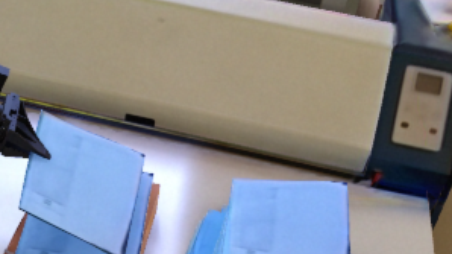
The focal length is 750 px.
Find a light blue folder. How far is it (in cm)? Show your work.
Location: (93, 186)
Endpoints: (27, 162), (134, 208)
Size in pixels = sqrt((134 - 27)^2 + (208 - 162)^2) = 116 px
Real size ≈ 19.8 cm
Distance from the camera = focal length * real size / size in pixels = 750 * 19.8 / 116 = 128.0 cm
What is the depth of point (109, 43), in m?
1.71
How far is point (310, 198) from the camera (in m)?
1.39
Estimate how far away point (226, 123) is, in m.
1.66
